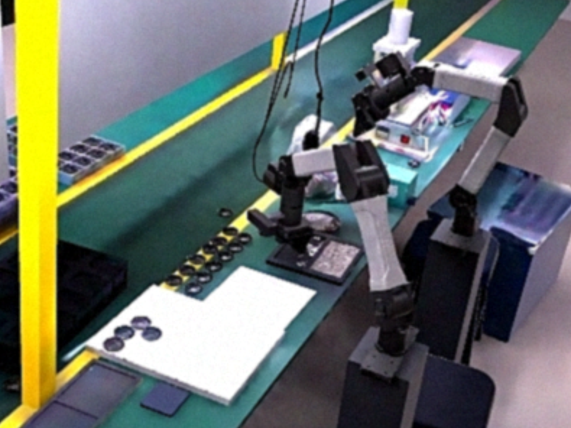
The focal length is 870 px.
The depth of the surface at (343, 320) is 3.27m.
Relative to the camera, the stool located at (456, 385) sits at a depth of 2.29m.
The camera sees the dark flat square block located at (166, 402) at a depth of 1.68m.
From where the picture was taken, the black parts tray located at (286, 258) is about 2.19m away.
